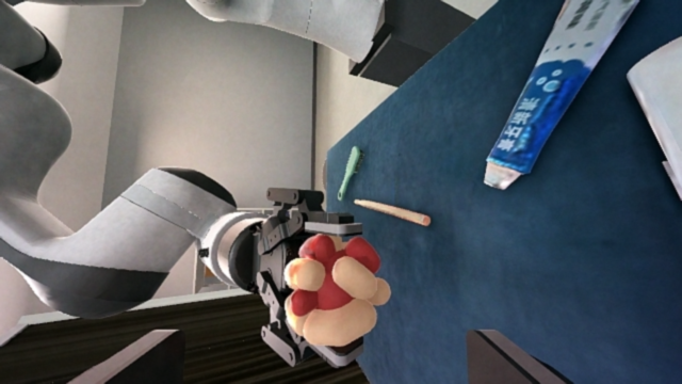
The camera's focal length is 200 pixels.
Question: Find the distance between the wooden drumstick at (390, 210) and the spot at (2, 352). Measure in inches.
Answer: 49.5 inches.

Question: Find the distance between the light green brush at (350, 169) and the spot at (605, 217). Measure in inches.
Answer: 16.4 inches.

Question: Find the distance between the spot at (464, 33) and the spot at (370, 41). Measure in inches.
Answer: 9.3 inches.

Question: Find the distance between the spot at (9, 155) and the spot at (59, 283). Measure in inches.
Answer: 6.9 inches.

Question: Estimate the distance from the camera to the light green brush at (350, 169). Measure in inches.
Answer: 20.3 inches.

